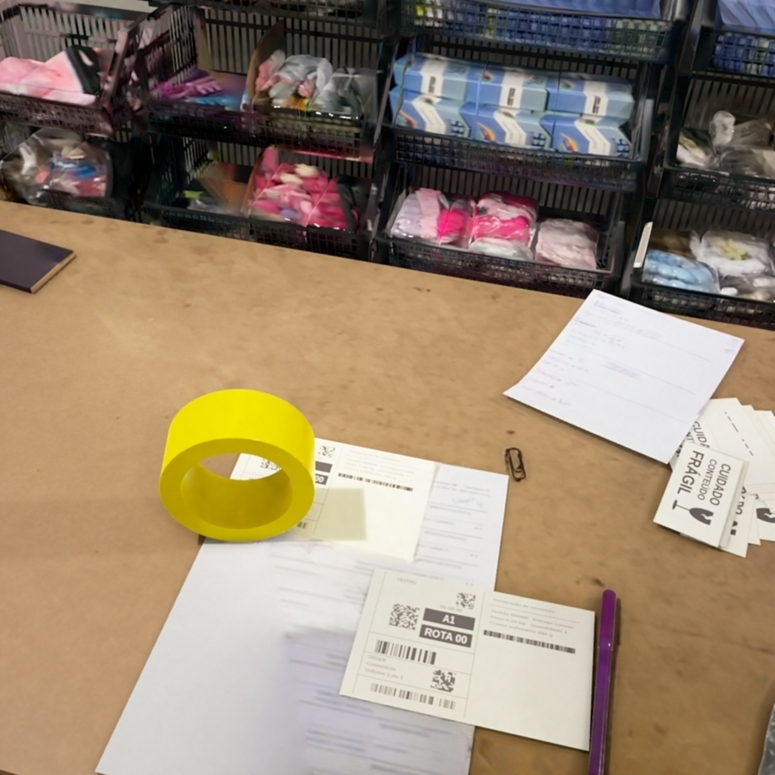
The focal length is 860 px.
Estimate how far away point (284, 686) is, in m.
0.54
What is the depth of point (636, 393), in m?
0.77
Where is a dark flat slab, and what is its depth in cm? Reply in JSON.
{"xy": [20, 264], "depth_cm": 87.5}
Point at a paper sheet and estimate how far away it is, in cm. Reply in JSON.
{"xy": [611, 372], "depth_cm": 79.3}
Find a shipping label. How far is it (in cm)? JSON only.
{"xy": [444, 636], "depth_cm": 57.2}
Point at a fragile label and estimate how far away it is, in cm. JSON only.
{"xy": [695, 508], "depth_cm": 66.6}
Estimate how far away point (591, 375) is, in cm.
78.9
